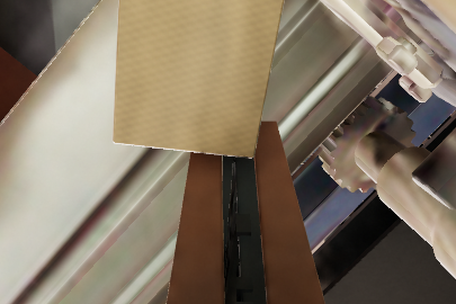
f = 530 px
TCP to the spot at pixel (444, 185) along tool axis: 0.084 m
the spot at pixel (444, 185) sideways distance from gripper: 0.092 m right
